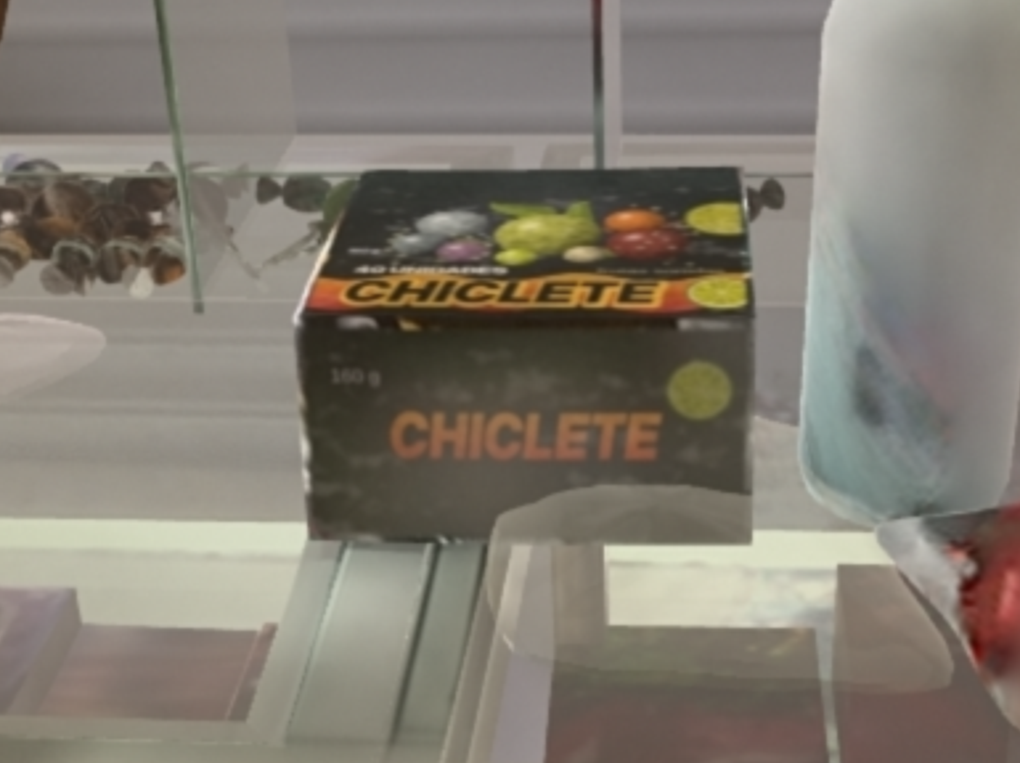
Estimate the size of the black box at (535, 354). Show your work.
Physical size: about 12.5 cm
Opposite edges: (296, 357), (754, 353)
Size in pixels = sqrt((754 - 296)^2 + (357 - 353)^2) = 458 px
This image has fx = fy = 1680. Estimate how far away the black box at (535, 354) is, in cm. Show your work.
Depth = focal length * physical size / size in pixels = 1680 * 12.5 / 458 = 45.9 cm
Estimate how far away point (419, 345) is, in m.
0.458
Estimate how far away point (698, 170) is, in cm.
55.2
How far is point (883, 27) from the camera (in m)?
0.423
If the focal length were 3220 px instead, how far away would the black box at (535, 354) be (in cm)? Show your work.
Depth = focal length * physical size / size in pixels = 3220 * 12.5 / 458 = 87.9 cm
